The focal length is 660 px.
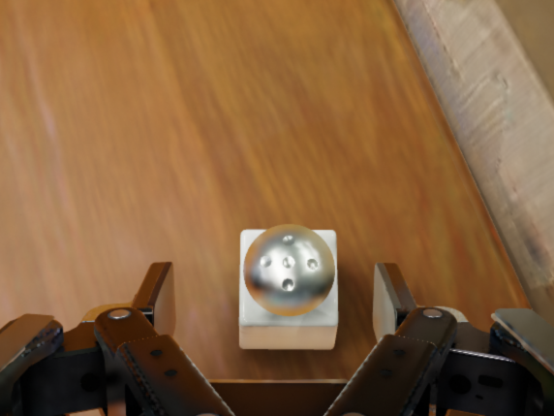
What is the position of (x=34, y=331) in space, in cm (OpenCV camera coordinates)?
(-5.5, 2.8, 15.0)

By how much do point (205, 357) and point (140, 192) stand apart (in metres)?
0.070

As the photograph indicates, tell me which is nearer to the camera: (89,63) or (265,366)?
(265,366)

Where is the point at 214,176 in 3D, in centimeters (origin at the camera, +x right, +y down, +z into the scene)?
(-2.5, -1.3, 26.5)

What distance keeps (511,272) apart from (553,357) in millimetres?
123

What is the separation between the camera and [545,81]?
0.804 feet

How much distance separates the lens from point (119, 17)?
11.20 inches

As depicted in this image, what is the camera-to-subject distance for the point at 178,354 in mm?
132

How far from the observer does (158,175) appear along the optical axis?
0.265m

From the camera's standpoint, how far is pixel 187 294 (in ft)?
0.829

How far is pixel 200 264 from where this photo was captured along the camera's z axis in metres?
0.256

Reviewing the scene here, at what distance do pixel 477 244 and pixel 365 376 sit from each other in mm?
147

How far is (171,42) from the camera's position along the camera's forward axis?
28.1 centimetres

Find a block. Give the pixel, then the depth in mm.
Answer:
(278, 282), 175 mm

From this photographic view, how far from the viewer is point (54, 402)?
153 millimetres

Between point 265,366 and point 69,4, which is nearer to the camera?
point 265,366

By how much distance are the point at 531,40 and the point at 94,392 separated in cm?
19.4

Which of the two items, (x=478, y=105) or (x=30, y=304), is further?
(x=478, y=105)
